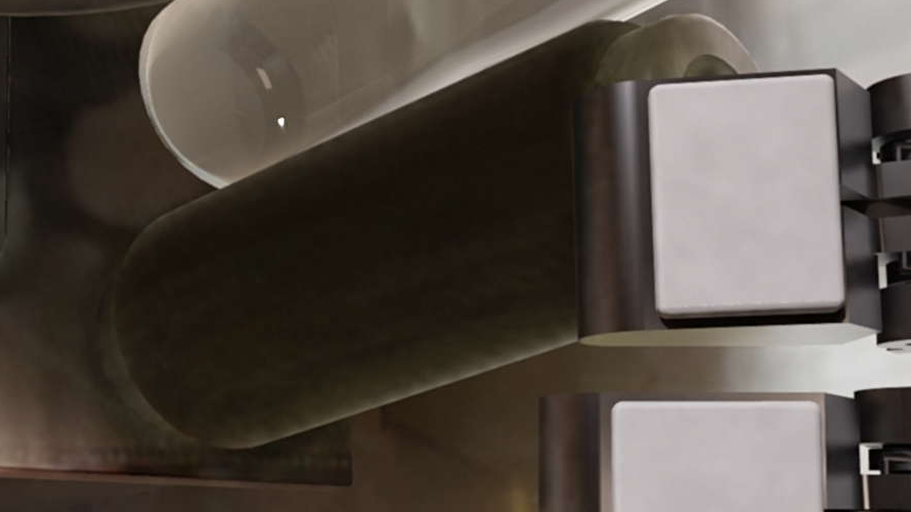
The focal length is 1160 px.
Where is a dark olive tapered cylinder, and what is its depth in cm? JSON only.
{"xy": [187, 327], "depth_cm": 27.9}
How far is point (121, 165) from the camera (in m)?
0.34
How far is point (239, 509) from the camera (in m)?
0.52
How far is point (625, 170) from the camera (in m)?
0.13
